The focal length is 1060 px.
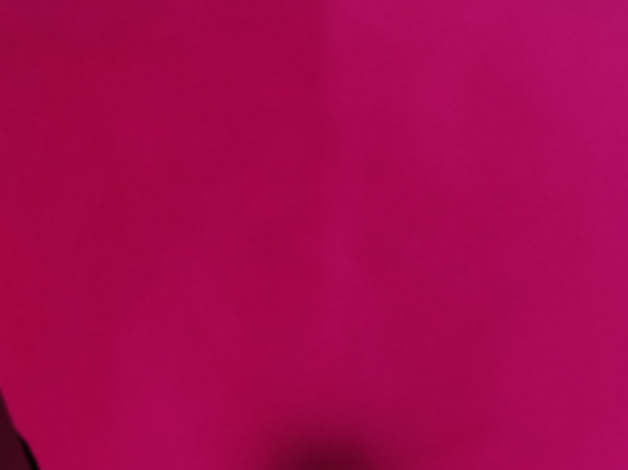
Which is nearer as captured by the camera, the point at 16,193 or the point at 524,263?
the point at 16,193

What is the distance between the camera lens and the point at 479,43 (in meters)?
0.12

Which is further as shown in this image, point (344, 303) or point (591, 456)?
point (344, 303)

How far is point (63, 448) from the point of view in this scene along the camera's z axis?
0.468ft

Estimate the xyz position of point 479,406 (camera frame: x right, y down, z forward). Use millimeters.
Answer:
(26, 27, 165)

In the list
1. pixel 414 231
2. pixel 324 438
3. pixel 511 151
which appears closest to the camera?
pixel 511 151

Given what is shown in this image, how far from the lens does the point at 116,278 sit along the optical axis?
150mm

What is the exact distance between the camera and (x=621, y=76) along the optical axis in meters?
0.11

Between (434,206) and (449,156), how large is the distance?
12 mm

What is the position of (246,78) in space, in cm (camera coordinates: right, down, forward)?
(-0.9, -2.0, 13.5)

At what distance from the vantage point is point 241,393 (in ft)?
0.58

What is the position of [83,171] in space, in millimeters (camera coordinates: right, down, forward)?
(-28, -8, 131)

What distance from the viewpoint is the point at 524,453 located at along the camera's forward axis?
0.509ft

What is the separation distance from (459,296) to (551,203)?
0.100 ft

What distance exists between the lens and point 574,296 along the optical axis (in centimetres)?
14.1

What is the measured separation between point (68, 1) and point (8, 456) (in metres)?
0.09

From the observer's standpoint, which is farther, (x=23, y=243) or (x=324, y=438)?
(x=324, y=438)

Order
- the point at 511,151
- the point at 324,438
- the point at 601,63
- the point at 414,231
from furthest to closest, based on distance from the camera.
the point at 324,438
the point at 414,231
the point at 511,151
the point at 601,63

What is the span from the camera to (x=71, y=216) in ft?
0.44

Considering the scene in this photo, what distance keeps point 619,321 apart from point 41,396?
74mm

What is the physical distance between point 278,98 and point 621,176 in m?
0.05

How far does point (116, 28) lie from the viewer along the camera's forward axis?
0.385ft

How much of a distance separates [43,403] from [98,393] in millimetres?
14
